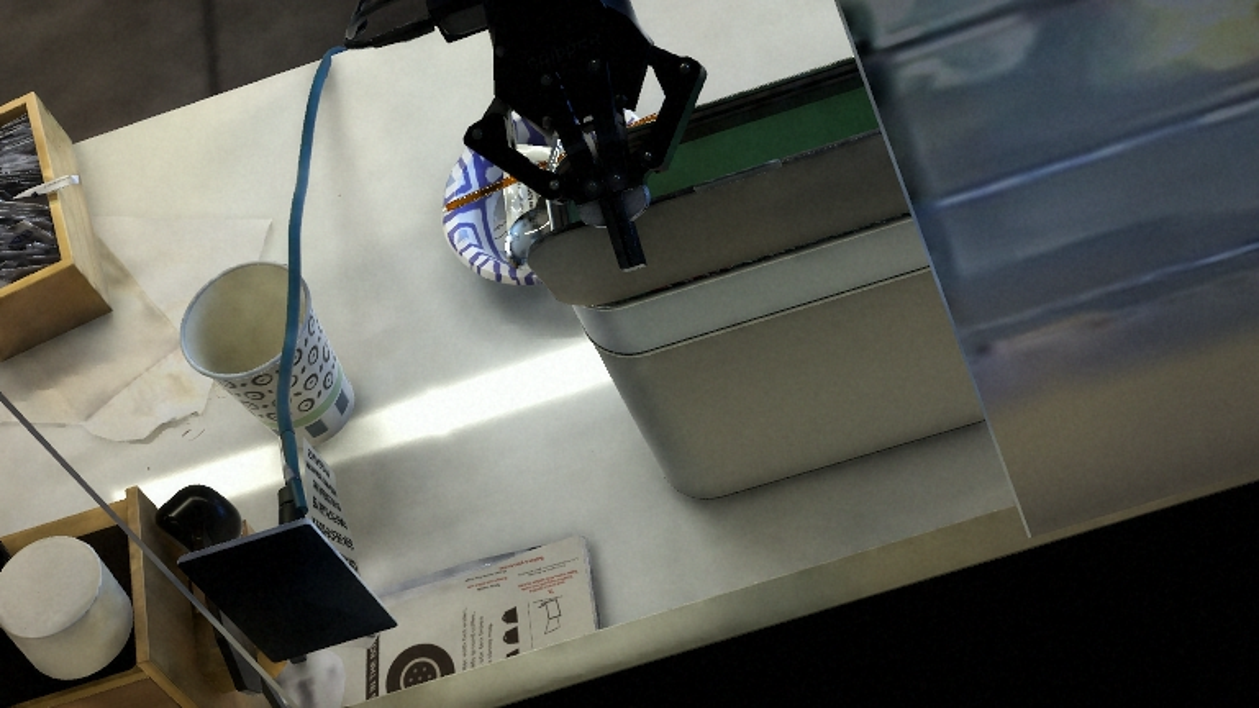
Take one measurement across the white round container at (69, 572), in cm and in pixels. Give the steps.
True span ≈ 7.9 cm
Edges: (16, 552), (110, 661)
Span in pixels = √((110 − 16)² + (661 − 552)²) = 144 px
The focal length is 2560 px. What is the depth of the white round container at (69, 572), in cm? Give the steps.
Depth = focal length × true span ÷ span in pixels = 2560 × 7.9 ÷ 144 = 140.4 cm
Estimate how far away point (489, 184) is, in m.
1.731
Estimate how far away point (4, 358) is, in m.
1.791
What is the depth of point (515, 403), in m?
1.646
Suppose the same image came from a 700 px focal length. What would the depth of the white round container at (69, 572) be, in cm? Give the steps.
Depth = focal length × true span ÷ span in pixels = 700 × 7.9 ÷ 144 = 38.4 cm
